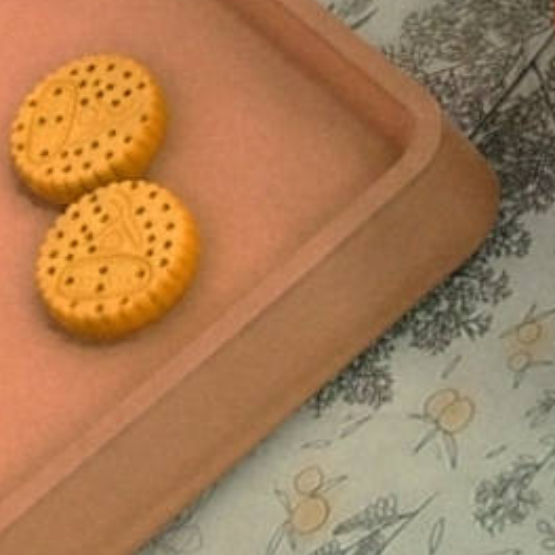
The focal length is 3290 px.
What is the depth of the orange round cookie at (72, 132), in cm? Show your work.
Real size ≈ 4.9 cm
Opposite edges: (10, 156), (165, 98)
Size in the image = √((165 - 10)² + (156 - 98)²) = 165 px
Depth = focal length · real size / size in the image = 3290 · 4.9 / 165 = 97.7 cm
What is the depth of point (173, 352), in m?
0.93
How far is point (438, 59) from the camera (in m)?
0.97
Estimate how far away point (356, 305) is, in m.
0.91
